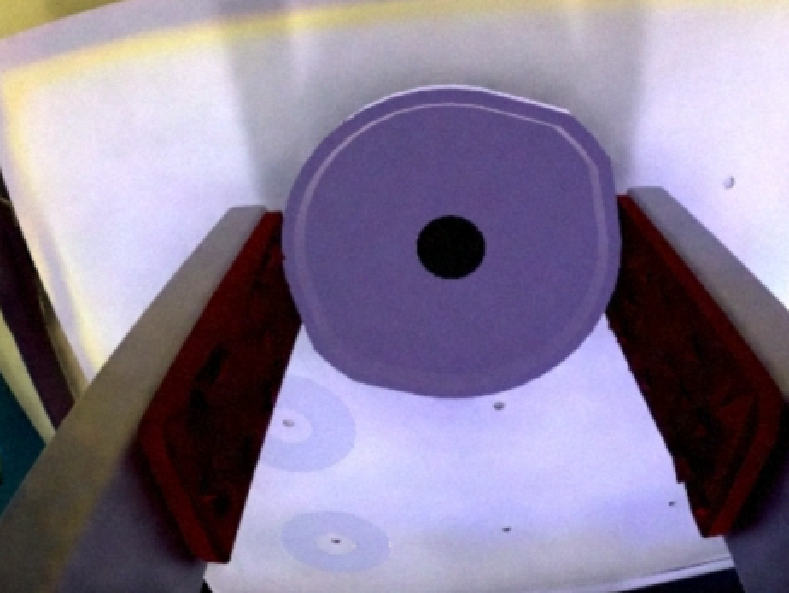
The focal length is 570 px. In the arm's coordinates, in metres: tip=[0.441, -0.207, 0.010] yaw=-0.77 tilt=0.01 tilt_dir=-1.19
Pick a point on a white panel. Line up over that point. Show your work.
White panel: at (299, 528)
Where the gripper would land: (446, 211)
Error right in the picture ~ -0.037 m
Error up in the picture ~ -0.077 m
Picture right, in the arm's axes = (cos(yaw), sin(yaw)) = (cos(-0.77), sin(-0.77)) = (0.718, -0.696)
Picture up, in the arm's axes = (-sin(yaw), cos(yaw)) = (0.696, 0.718)
Move = error right * picture right + error up * picture up = -0.037 * (0.718, -0.696) + (-0.077) * (0.696, 0.718) = (-0.080, -0.030) m
New position = tip + move = (0.441, -0.207) + (-0.080, -0.030) = (0.361, -0.237) m
Length of the move = sqrt((-0.080)**2 + (-0.030)**2) = 0.085 m
Lined up to begin with (within 0.02 m)? 0.085 >= 0.02, so no
